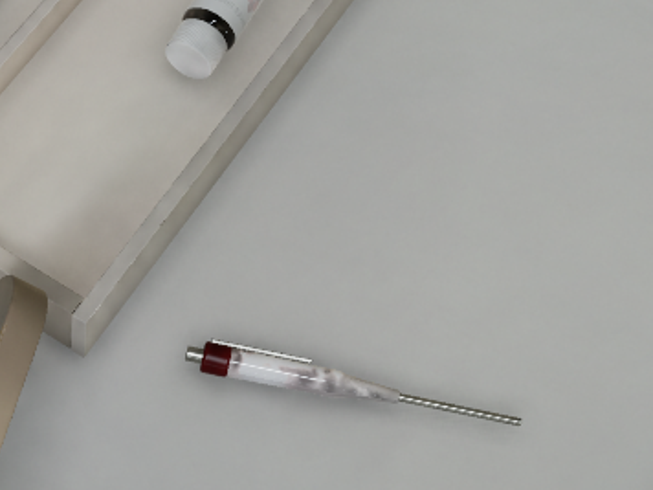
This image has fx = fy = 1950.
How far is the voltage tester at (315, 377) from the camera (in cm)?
71.9
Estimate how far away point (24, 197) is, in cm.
75.1
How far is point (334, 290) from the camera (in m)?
0.75
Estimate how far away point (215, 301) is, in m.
0.74
